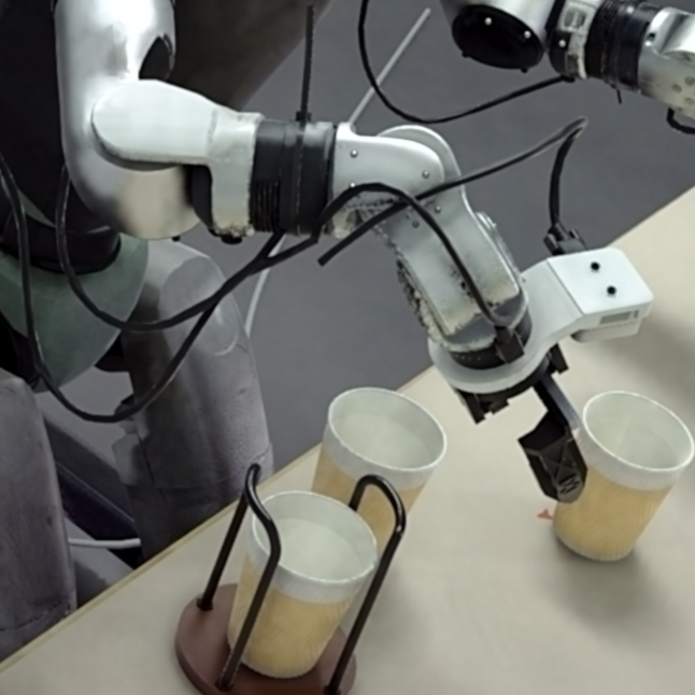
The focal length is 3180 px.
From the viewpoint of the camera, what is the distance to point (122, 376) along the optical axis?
10.554 ft

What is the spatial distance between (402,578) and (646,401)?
0.637 ft

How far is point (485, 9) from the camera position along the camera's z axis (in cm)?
211.2

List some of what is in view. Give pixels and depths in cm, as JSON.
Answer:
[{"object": "black wire cup holder", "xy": [227, 674], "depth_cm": 174.4}]

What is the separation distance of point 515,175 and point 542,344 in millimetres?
2038

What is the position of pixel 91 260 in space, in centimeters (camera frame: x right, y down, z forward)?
(-16.8, -5.7, 208.8)

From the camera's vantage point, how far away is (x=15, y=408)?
2.039 metres

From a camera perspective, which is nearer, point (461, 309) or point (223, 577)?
point (461, 309)

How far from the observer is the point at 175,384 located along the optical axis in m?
2.202

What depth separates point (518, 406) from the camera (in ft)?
6.724

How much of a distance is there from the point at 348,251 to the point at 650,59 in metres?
1.422

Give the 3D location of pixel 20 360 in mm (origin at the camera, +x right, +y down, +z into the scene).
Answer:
(-214, 9, 2087)

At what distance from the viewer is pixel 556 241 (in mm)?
1750

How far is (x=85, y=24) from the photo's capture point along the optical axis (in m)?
1.709

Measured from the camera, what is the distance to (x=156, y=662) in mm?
1766

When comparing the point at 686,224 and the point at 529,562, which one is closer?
the point at 529,562

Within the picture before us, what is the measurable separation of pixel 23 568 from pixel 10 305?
172mm

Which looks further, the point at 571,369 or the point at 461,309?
the point at 571,369
